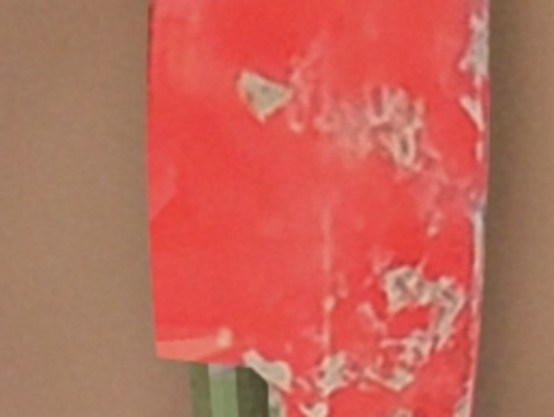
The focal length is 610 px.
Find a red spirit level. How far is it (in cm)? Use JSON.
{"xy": [378, 18], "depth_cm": 10.2}
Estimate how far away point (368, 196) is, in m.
0.10
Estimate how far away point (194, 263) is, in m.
0.10
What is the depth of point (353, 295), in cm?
10.5
